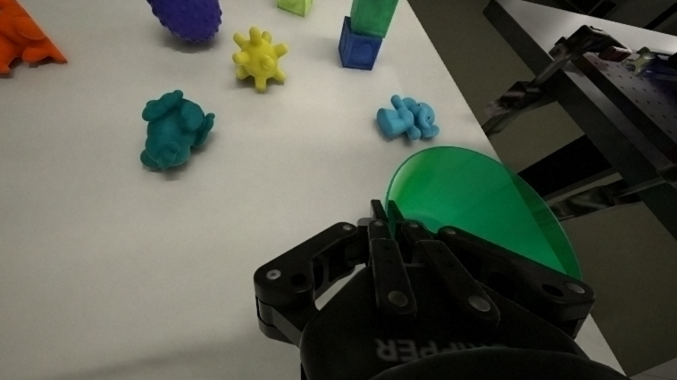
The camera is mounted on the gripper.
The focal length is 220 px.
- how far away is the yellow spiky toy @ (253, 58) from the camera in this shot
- 10.9 inches
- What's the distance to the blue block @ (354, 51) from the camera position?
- 13.9 inches
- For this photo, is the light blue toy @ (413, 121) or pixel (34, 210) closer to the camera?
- Pixel (34, 210)
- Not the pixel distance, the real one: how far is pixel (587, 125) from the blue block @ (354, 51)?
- 13.2 inches
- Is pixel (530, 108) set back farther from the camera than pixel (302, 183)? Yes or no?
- Yes
